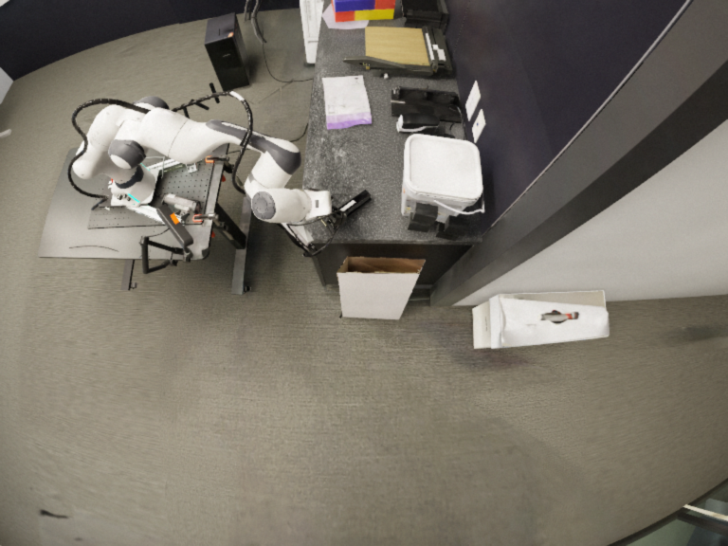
So how far away from us is the gray cylinder seen at (189, 203) in this picture? Answer: About 1.20 m
how far past the black stapler seen at (360, 201) is the cardboard box seen at (356, 276), depth-wise Answer: About 0.24 m
How far away from the viewer does the white carton seen at (543, 320) sit? Answer: About 1.53 m
In the actual world, the paper trimmer seen at (405, 53) is how far from the black stapler seen at (360, 201)? Answer: About 0.76 m
camera to the paper trimmer seen at (405, 53) distance pls Answer: About 1.30 m
Give me the depth of point (183, 427). Answer: About 1.73 m
What's the distance from my viewpoint to point (492, 21)? Answer: About 0.88 m
Is the separation between point (346, 434) and the camera under 3 m? True or false? Answer: True
